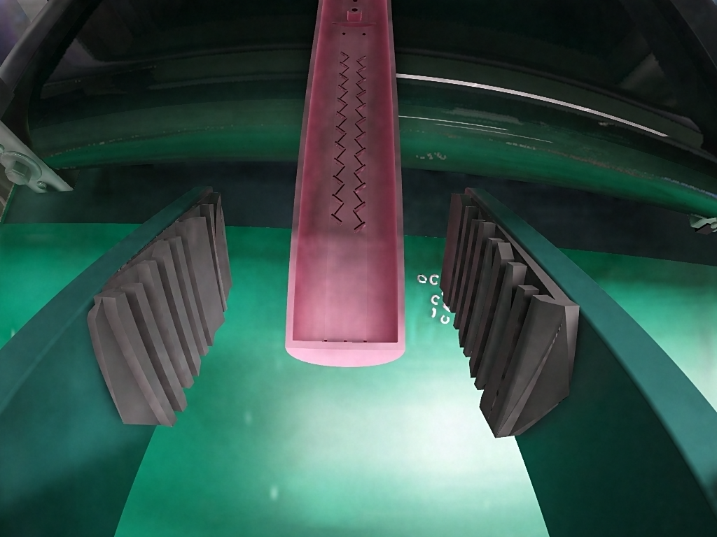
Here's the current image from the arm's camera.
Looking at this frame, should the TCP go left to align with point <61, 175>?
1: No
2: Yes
2
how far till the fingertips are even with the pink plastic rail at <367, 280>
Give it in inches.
0.4in
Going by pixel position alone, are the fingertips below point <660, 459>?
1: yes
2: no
2
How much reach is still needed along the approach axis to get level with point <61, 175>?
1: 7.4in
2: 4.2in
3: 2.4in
2
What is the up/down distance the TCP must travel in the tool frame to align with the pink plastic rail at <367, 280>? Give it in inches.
down: 0.7in
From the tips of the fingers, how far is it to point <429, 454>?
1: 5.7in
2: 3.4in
1
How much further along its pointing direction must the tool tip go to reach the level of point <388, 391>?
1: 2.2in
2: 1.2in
1
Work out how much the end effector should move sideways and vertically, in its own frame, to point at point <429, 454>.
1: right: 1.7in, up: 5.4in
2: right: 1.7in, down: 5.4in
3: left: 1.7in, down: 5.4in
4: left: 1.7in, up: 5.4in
2
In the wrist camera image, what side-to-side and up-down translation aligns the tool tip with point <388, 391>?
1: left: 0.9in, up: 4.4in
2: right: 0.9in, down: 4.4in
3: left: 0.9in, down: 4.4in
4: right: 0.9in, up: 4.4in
2
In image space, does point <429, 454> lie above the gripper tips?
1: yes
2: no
2
